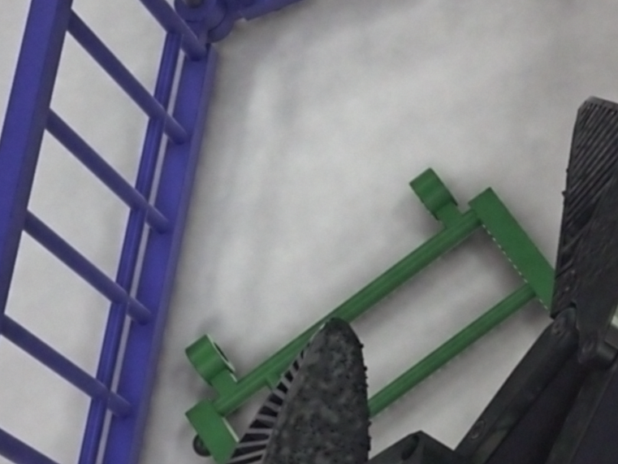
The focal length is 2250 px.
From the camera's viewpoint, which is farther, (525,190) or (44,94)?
(525,190)

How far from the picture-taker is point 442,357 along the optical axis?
2.053ft

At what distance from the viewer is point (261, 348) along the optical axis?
0.65 m

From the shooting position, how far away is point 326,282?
0.65 m

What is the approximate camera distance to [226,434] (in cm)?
63.5

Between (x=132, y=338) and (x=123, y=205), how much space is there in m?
0.05

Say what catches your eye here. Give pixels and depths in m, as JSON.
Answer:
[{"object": "panel", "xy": [459, 227], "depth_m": 0.636}]

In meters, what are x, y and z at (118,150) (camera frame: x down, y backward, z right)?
(-0.025, -0.689, -0.058)

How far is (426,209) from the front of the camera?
65.2cm

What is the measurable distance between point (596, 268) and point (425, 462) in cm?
5.0

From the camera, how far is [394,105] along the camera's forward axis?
666 mm

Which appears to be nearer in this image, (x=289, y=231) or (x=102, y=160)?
(x=102, y=160)

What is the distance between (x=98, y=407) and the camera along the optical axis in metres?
0.62

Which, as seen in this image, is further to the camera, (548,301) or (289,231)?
(289,231)

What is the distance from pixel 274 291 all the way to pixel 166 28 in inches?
3.25

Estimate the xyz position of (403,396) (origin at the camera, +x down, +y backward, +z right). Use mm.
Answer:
(46, -635, 27)

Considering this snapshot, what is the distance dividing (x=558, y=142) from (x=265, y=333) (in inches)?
3.97

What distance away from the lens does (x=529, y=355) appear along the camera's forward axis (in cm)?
42.6
